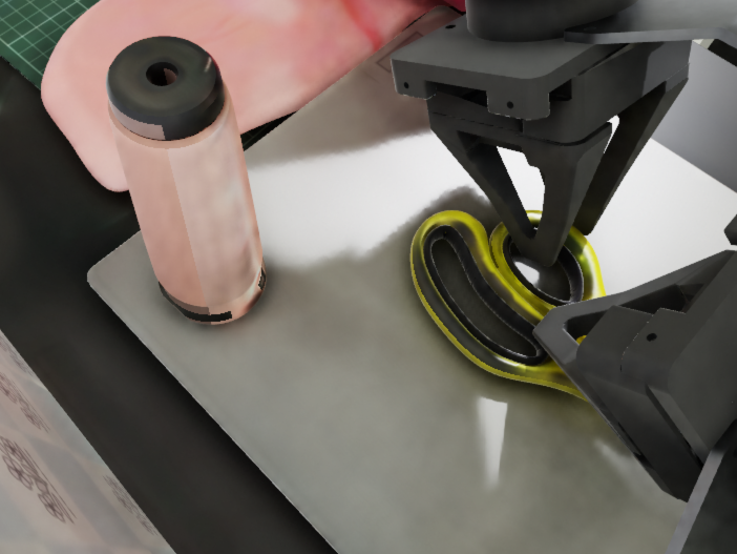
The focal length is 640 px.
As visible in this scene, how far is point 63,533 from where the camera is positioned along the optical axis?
0.151 metres

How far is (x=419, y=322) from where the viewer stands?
27.8 centimetres

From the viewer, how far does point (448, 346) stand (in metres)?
0.275

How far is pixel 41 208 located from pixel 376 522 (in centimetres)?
22.0

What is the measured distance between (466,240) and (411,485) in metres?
0.106

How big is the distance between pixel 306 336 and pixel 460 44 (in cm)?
12.8

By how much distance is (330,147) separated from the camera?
0.316 meters

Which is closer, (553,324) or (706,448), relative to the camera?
(706,448)

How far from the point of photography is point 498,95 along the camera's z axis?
202mm

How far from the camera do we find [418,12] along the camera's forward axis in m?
0.374

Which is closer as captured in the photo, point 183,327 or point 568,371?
point 568,371

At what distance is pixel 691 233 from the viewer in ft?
1.023

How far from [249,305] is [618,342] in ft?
0.494

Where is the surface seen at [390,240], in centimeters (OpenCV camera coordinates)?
(0.9, -1.7, 29.6)

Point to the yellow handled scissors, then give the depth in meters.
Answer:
(493, 286), 0.278 meters

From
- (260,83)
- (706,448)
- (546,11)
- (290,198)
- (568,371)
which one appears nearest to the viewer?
(706,448)

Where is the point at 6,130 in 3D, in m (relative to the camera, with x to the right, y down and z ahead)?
(-0.195, -0.079, 0.329)

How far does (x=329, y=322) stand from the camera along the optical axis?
0.900 feet
